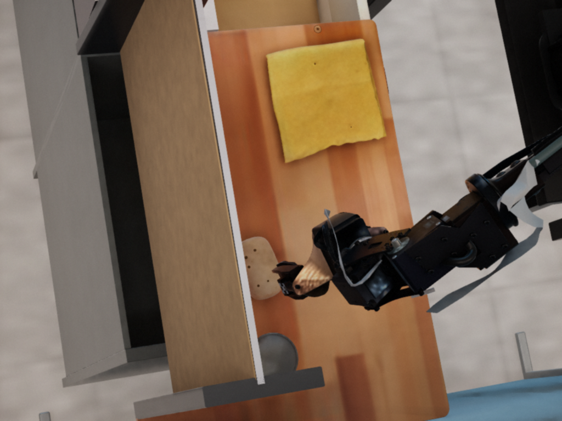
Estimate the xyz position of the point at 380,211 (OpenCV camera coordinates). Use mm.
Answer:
(98, 1, 1087)

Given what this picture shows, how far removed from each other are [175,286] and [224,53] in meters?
0.256

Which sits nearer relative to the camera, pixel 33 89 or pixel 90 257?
pixel 90 257

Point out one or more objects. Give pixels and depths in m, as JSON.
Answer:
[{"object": "yellow cloth", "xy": [322, 80], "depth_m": 1.089}]

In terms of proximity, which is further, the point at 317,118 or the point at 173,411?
the point at 317,118

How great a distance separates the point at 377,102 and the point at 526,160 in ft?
1.048

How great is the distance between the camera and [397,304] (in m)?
1.073

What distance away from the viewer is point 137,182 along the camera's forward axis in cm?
127.6

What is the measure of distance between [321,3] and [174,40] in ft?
1.352

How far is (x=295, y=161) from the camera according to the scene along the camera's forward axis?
1071 mm

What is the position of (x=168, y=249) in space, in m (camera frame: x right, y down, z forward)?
(-0.097, 0.034, 0.951)

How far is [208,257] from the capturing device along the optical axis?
0.825m

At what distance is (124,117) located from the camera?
128.4 cm

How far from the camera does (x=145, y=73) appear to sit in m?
0.956

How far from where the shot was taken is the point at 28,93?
146.3 centimetres

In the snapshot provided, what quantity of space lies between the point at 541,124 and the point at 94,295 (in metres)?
0.509

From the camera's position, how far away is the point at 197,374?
90.3cm

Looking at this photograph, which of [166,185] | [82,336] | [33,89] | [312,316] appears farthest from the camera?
[33,89]
